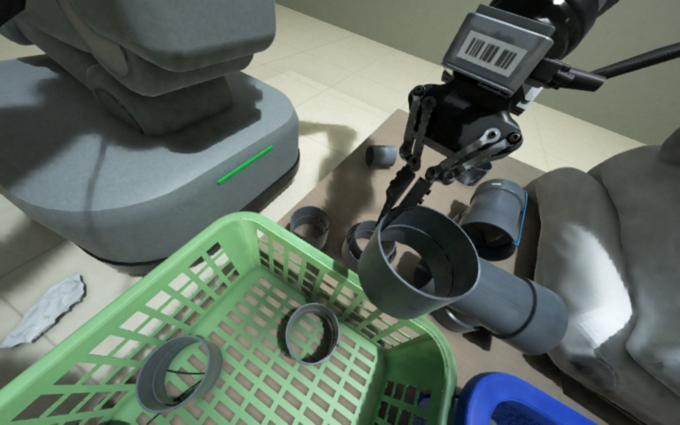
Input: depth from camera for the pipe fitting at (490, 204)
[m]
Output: 0.43 m
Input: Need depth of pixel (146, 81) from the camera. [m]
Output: 0.27 m
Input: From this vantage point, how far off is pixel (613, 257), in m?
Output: 0.37 m
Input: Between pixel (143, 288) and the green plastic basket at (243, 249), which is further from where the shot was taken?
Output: The green plastic basket at (243, 249)
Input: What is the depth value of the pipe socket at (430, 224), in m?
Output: 0.22 m
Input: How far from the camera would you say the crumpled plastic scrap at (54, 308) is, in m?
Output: 0.40 m
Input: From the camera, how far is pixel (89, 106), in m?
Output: 0.40 m
